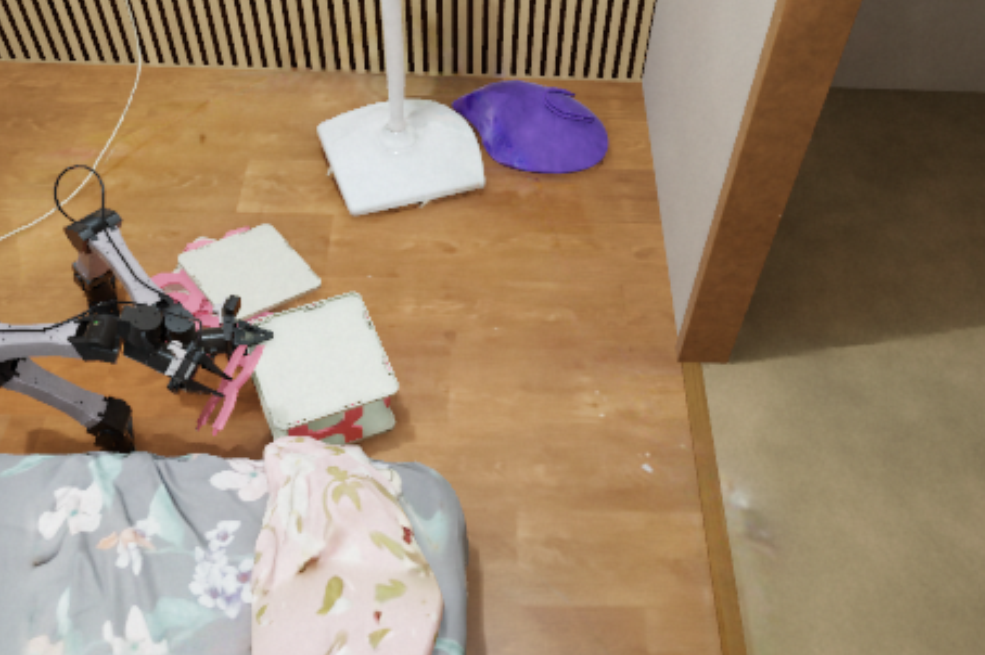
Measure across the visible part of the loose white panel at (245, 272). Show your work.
Physical size ≈ 26.9 cm
Edges: (201, 291), (297, 252)
Size in the image = √((297 − 201)² + (291 − 252)²) = 104 px
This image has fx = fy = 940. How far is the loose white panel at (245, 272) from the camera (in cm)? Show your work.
Depth = focal length × physical size / size in the image = 940 × 26.9 / 104 = 243.1 cm
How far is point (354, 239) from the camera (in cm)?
251.8
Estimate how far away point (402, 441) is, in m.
2.135
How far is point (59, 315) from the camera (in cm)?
232.2
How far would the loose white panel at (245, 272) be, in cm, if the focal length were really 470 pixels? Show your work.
Depth = focal length × physical size / size in the image = 470 × 26.9 / 104 = 121.6 cm
